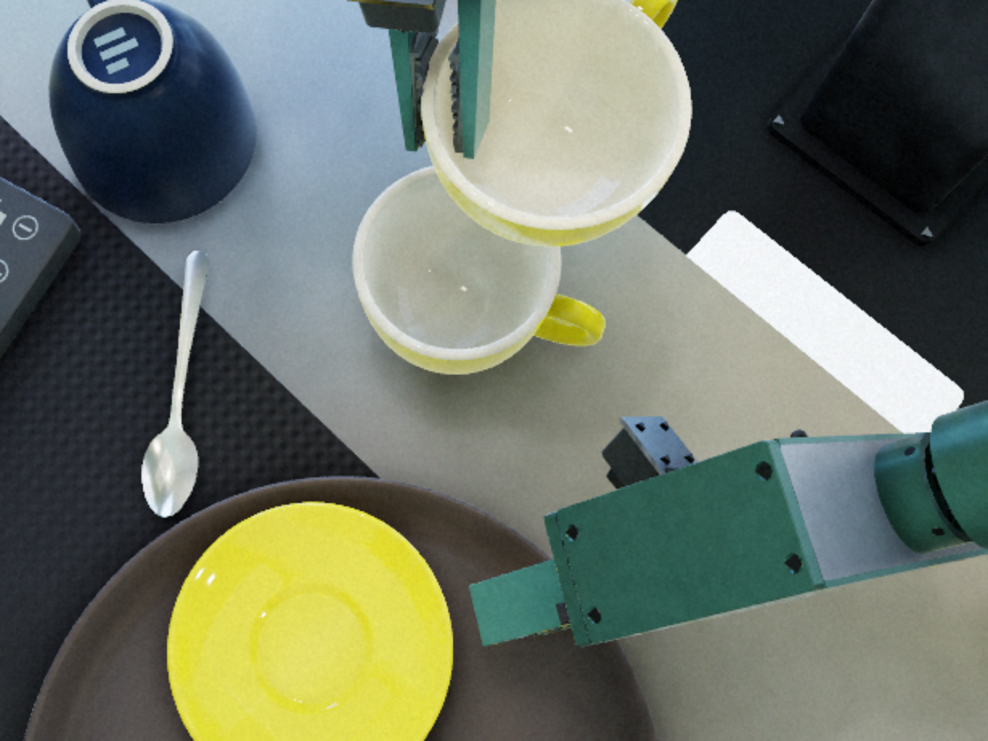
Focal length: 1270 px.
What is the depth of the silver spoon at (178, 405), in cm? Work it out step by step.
Real size ≈ 13.4 cm
Edge pixels: (163, 517), (201, 251)
Size in pixels = √((201 − 163)² + (517 − 251)²) = 269 px
Depth = focal length × real size / size in pixels = 1270 × 13.4 / 269 = 63.3 cm
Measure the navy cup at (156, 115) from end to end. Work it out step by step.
Real size ≈ 11.2 cm
Edge pixels: (51, 64), (250, 161)
Size in pixels = √((250 − 51)² + (161 − 64)²) = 221 px
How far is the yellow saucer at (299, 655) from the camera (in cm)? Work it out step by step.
Real size ≈ 12.4 cm
Edge pixels: (170, 622), (451, 622)
Size in pixels = 451 − 170 = 281 px
Depth = focal length × real size / size in pixels = 1270 × 12.4 / 281 = 56.0 cm
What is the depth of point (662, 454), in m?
0.471
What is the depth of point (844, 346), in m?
0.837
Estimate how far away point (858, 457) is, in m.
0.400
